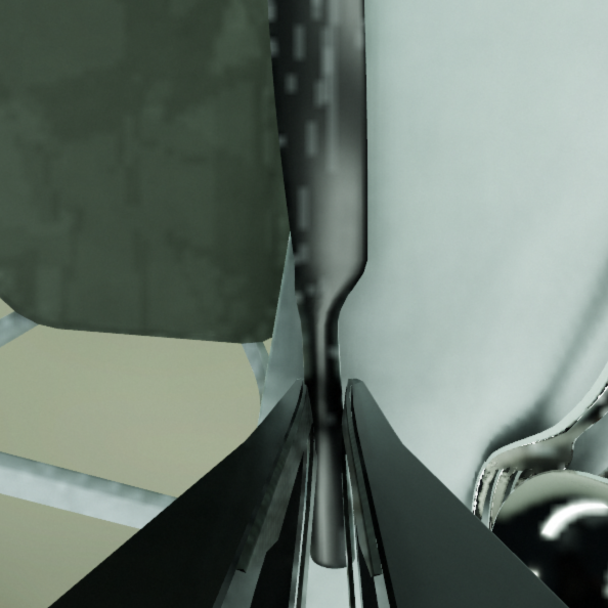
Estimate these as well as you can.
Relative to the camera, the spot at x=315, y=237 sits at a depth of 75 mm.
In camera coordinates, the spot at x=527, y=515 has a depth of 122 mm.
The z-distance from the camera to the spot at x=363, y=43 is 57 mm.
The spot at x=555, y=152 lies at roughly 70 mm from the camera.
Comparing the spot at x=477, y=251 with the spot at x=243, y=602, the nearer to the camera is the spot at x=243, y=602.
The spot at x=527, y=515 and the spot at x=315, y=237 are 125 mm apart.
Judging by eye, the spot at x=66, y=304 is 483 mm from the camera.
